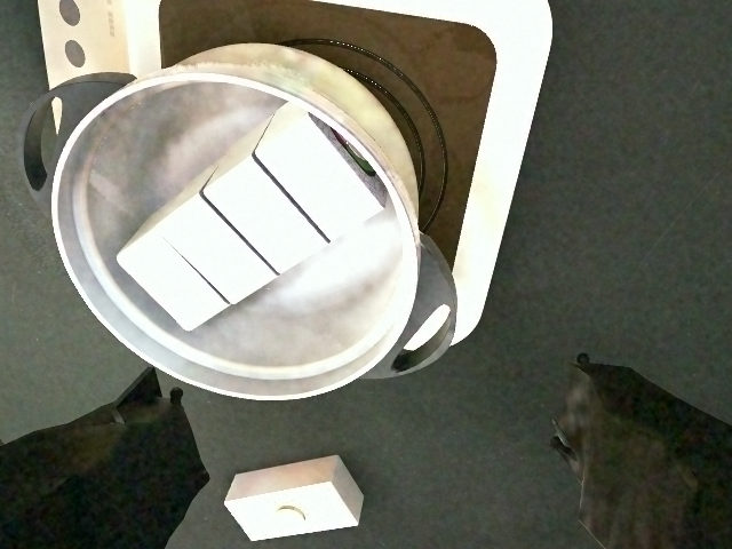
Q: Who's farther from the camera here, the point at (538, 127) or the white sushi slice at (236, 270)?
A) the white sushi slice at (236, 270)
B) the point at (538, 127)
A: B
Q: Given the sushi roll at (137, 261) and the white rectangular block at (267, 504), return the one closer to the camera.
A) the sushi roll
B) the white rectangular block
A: A
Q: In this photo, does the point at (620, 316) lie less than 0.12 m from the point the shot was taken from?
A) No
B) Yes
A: A
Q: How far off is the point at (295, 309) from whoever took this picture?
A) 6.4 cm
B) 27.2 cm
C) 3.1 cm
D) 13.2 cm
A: B
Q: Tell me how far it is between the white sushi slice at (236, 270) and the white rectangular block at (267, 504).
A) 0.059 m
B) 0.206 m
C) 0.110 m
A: B
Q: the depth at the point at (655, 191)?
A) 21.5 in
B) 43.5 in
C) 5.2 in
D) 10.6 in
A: D
